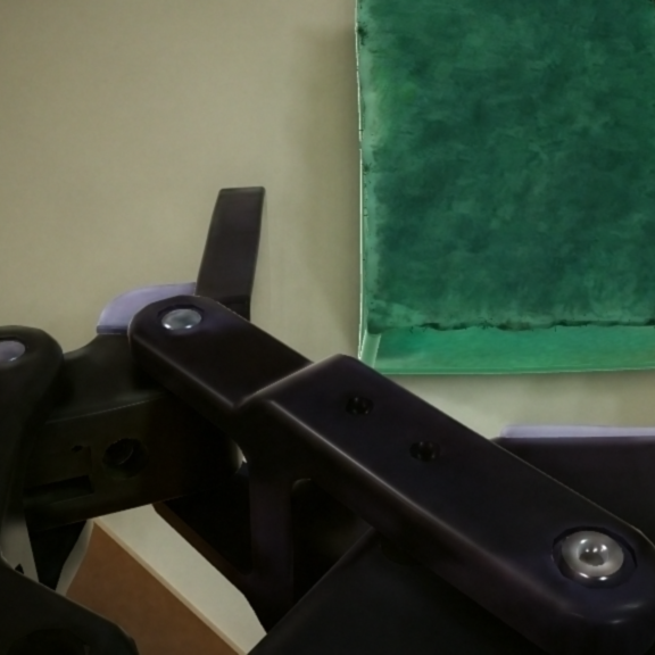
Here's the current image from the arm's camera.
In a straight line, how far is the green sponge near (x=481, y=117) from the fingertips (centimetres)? 2.4 centimetres
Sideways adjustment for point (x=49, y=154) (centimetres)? left by 8.9 centimetres
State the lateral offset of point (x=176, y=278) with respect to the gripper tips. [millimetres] left by 63 millimetres
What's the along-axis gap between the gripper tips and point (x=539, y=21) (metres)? 0.040 metres
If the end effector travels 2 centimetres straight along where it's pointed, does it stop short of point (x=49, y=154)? yes
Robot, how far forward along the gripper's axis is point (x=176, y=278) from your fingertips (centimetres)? 1.4 centimetres
